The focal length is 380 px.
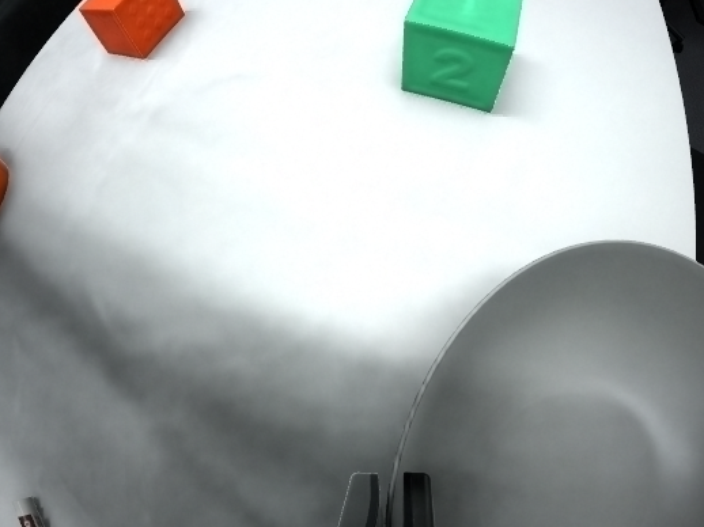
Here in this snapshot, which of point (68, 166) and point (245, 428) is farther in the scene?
point (68, 166)

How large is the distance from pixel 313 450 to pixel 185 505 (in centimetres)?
7.9

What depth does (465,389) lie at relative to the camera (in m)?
0.133

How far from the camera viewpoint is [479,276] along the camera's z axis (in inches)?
6.76

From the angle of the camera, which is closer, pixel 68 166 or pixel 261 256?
pixel 261 256

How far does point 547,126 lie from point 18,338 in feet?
1.205

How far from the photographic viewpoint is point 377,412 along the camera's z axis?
0.161 m

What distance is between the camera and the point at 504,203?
180 millimetres

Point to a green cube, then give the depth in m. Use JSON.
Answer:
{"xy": [461, 23], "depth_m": 0.149}

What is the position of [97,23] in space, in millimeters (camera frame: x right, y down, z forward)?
(-206, -172, 207)

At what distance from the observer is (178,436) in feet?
0.543

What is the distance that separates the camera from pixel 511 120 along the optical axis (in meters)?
0.193

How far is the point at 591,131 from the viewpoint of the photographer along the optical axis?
186mm

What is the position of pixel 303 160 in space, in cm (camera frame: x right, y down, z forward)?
(-2.7, -5.4, 19.7)

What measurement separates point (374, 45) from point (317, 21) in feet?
0.166

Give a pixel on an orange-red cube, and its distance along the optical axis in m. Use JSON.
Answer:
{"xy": [146, 4], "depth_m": 0.207}

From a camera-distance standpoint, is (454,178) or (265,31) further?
(265,31)

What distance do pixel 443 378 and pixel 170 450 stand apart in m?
0.144

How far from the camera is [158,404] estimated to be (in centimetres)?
17.1
